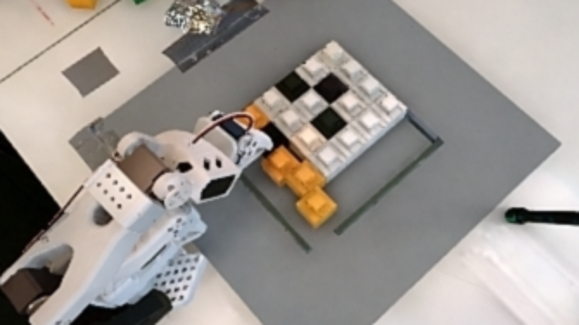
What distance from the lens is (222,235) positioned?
45.8 cm

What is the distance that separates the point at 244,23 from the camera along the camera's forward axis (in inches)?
22.89

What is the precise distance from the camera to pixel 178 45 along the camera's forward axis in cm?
57.7

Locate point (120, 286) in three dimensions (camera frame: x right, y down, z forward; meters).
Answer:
(-0.156, 0.119, 0.374)

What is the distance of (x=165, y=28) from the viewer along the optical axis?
0.590 m

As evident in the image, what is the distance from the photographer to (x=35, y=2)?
0.622 m

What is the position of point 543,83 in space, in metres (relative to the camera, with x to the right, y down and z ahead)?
(0.317, -0.090, 0.518)

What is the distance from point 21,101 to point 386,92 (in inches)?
17.88

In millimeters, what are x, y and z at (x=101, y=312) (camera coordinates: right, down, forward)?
(-242, 199, 515)

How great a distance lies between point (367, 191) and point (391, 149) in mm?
60

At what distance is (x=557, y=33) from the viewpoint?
0.547 metres

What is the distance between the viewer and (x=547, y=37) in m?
0.546

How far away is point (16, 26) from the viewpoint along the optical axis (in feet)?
1.990

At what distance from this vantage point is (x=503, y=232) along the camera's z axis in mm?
440
